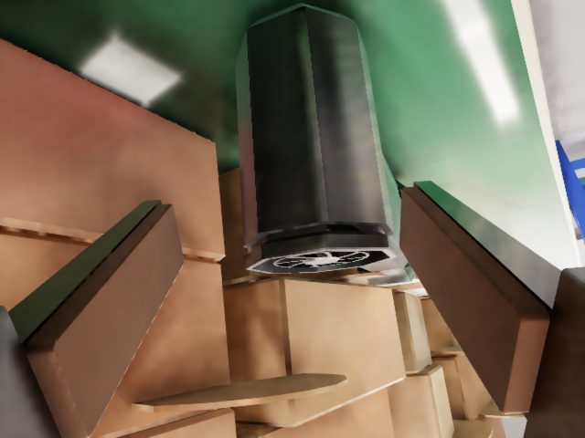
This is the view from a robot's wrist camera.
Estimate the camera's range to the surface at 43,275. Answer in centimeters. Leave out the unit.
Answer:
9.9
Can you tell me whether the surface at 573,92 or the surface at 366,98 is closer to the camera?
Answer:
surface at 366,98
Which has more distance from the camera: the surface at 88,117 or the surface at 378,397?
Answer:
surface at 378,397
Camera distance of the surface at 179,360 (centimeters)? Leave out the unit.
Answer:
12.6
